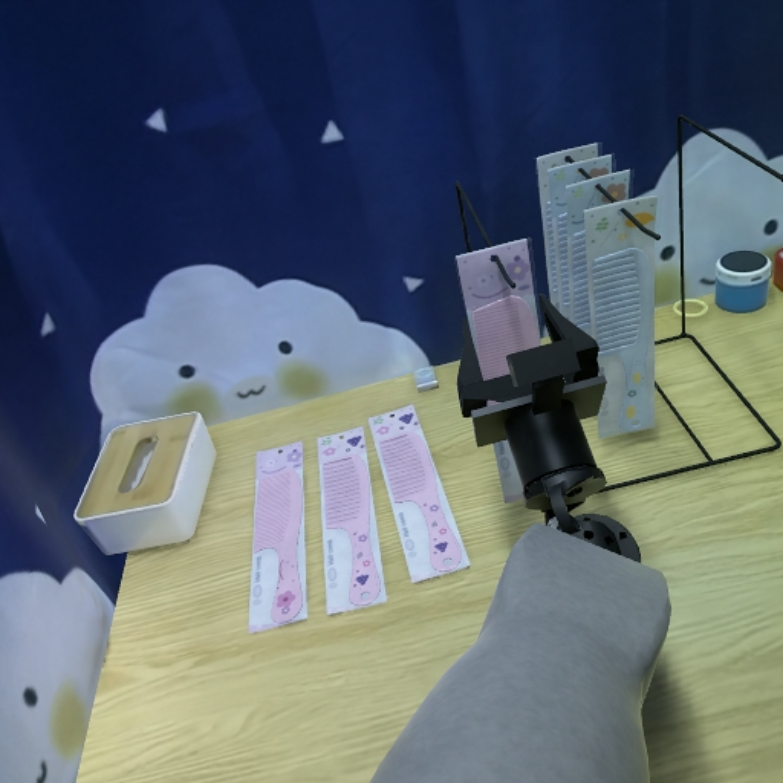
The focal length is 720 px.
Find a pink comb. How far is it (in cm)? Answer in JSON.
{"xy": [410, 459], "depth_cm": 81.4}
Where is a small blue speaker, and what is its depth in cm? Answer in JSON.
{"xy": [733, 289], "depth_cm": 87.4}
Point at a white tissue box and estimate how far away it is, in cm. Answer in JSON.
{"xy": [158, 529], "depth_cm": 78.7}
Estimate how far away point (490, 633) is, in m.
0.346
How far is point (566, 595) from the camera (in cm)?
37.2
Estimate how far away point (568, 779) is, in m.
0.241
